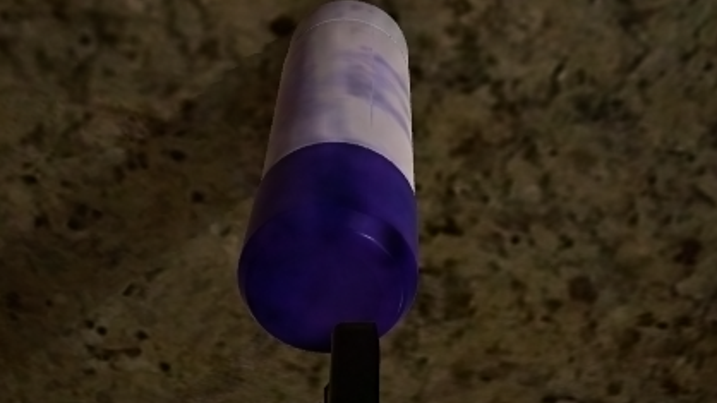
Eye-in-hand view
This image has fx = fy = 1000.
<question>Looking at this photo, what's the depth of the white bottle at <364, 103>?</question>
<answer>about 23.1 cm</answer>
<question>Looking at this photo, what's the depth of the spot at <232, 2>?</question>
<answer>about 28.6 cm</answer>
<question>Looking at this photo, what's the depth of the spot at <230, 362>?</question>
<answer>about 35.9 cm</answer>
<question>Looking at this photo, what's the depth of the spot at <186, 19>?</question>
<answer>about 28.9 cm</answer>
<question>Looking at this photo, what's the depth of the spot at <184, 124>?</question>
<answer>about 30.7 cm</answer>
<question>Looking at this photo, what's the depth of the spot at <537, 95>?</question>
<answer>about 29.9 cm</answer>
